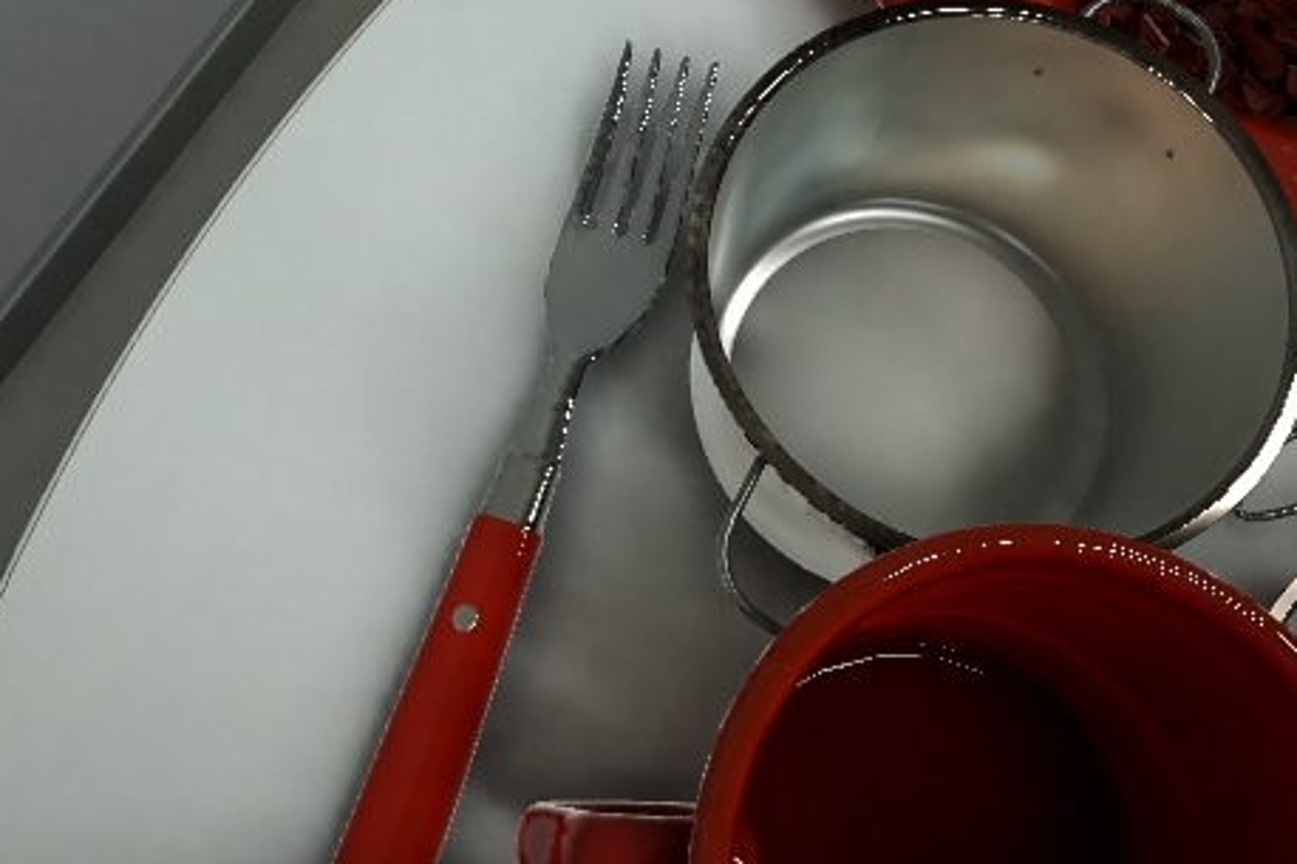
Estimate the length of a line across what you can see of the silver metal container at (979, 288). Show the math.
Physical size ≈ 9.7 cm
Endpoints: (691, 350), (1296, 221)
Apparent size = √((1296 − 691)² + (350 − 221)²) = 619 px
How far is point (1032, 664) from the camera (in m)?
0.22
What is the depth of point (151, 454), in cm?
24.1
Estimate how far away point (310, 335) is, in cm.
25.0
